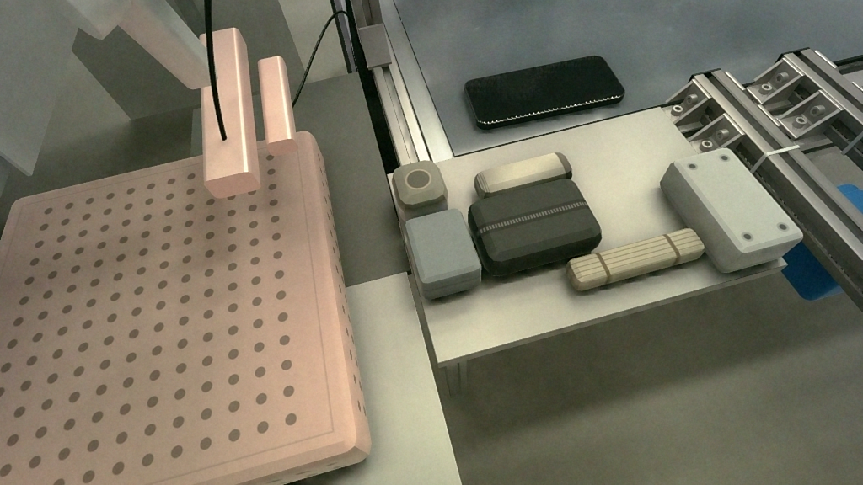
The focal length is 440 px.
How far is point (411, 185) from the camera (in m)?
0.36
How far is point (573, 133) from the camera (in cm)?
42.5
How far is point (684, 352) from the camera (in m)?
1.05
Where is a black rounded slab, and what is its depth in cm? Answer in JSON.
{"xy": [535, 98], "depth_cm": 44.1}
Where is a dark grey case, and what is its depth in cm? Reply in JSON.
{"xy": [517, 229], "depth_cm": 33.7}
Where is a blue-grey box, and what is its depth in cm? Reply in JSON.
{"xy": [442, 246], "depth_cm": 33.2}
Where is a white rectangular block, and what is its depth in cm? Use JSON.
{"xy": [736, 220], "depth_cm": 32.2}
